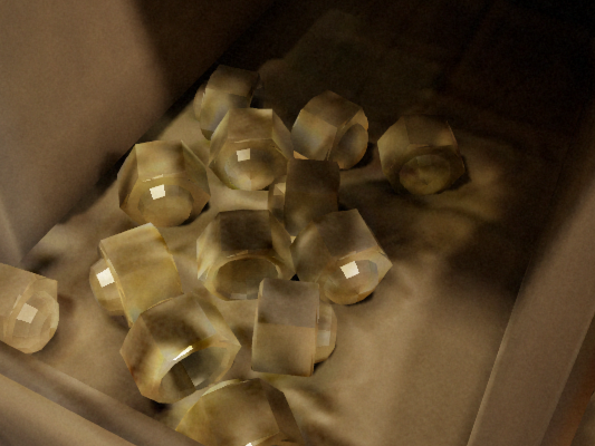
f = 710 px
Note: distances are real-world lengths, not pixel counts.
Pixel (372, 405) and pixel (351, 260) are 34 mm apart.
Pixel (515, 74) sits 252 mm from the camera.
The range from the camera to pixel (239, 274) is 184 mm.
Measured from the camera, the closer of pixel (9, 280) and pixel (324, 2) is pixel (9, 280).
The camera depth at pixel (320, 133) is 201 mm.
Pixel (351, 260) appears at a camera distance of 170 mm.
